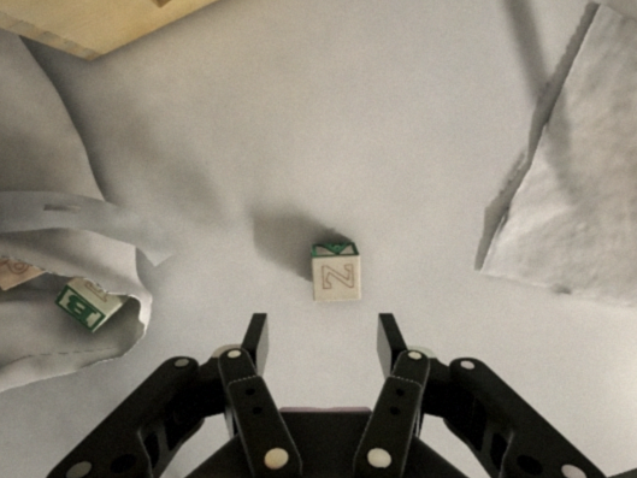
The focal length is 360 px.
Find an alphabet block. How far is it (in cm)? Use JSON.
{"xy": [342, 261], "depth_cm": 22.2}
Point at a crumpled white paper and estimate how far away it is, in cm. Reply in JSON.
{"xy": [577, 200], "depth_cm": 24.1}
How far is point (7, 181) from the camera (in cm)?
18.7
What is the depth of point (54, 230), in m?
0.19
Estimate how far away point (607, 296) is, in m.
0.26
